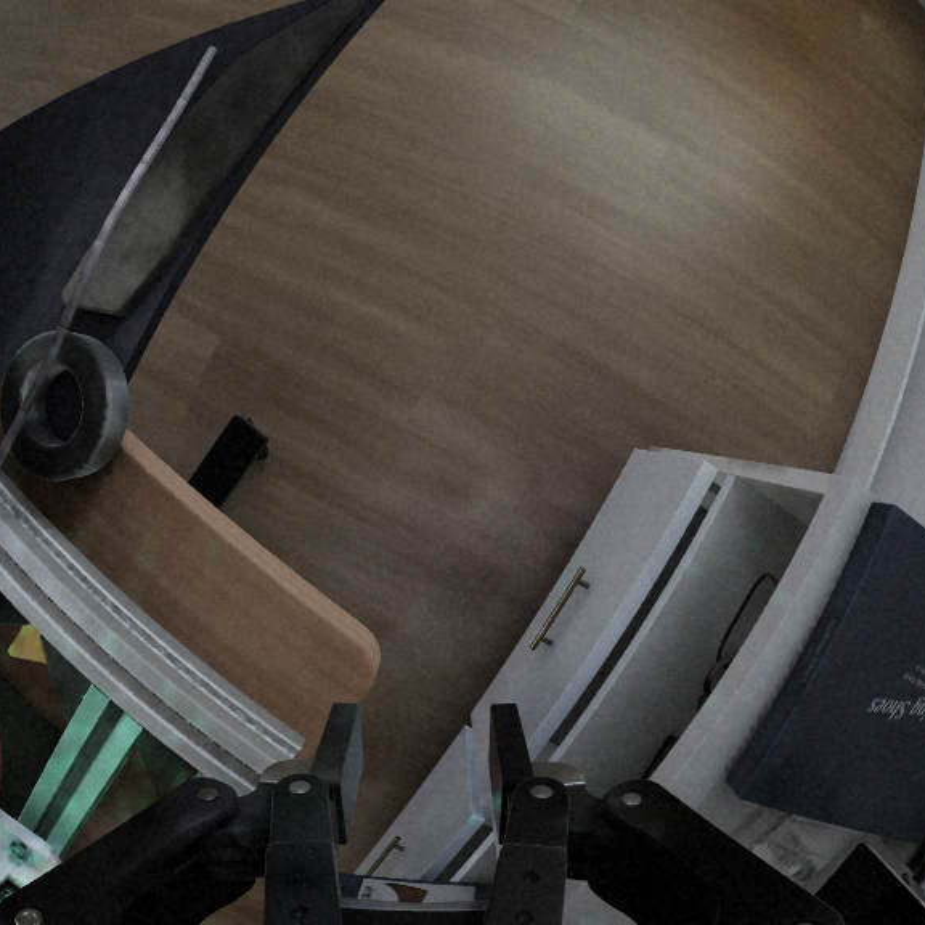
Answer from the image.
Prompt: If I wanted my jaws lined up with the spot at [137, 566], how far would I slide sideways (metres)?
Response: 0.164 m left

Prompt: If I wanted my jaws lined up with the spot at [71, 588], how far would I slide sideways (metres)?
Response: 0.188 m left

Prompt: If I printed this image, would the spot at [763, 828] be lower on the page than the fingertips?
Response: Yes

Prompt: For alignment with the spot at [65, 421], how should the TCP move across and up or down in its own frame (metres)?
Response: 0.210 m left, 0.087 m up

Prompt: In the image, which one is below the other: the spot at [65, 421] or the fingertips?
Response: The fingertips

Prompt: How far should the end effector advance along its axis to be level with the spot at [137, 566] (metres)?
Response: Approximately 0.143 m

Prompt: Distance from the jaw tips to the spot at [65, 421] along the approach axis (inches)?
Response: Approximately 5.7 in

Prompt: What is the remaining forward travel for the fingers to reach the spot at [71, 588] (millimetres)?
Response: Approximately 108 mm

